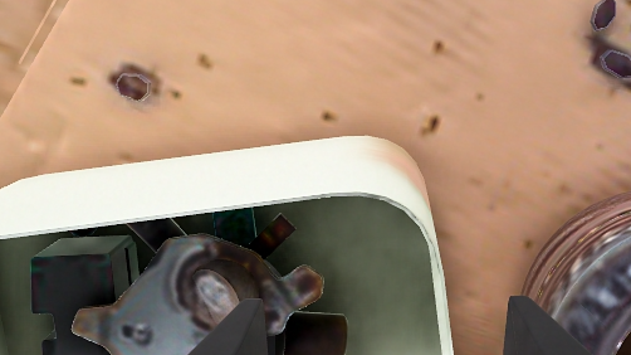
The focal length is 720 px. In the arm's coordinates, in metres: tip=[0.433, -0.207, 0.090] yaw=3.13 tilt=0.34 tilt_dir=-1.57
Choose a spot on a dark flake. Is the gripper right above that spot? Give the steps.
Dark flake: pixel (597, 19)
Spot straight below the gripper: (382, 185)
Offset right in the picture ≈ 0.063 m
Offset up in the picture ≈ 0.049 m
Picture right, in the arm's axes = (cos(yaw), sin(yaw)) = (cos(3.13), sin(3.13)) = (-1.000, 0.012)
Picture up, in the arm's axes = (-sin(yaw), cos(yaw)) = (-0.012, -1.000)
Move = offset right × picture right + offset up × picture up = 0.063 × (-1.000, 0.012) + 0.049 × (-0.012, -1.000) = (-0.064, -0.048) m
New position = tip + move = (0.433, -0.207) + (-0.064, -0.048) = (0.369, -0.255) m
Length of the move = √((-0.064)² + (-0.048)²) = 0.080 m
Lined up (within 0.02 m)? 0.080 ≥ 0.02, so no
